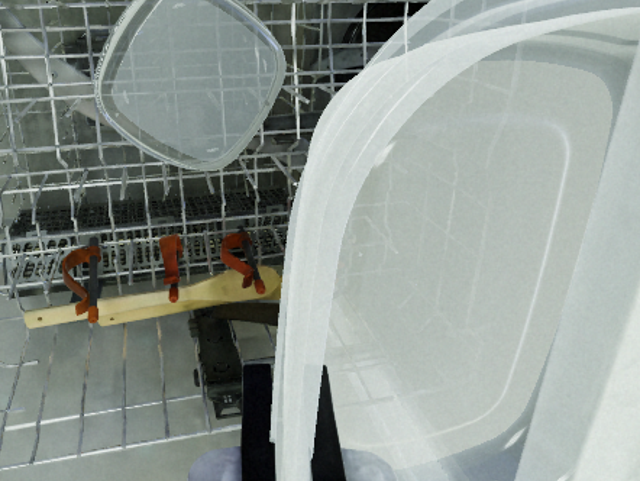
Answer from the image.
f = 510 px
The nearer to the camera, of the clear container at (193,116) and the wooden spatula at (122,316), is the clear container.
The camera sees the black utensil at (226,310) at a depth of 25 inches.
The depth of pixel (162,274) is 30 inches.
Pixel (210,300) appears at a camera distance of 25 inches.
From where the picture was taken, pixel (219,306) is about 26 inches away.
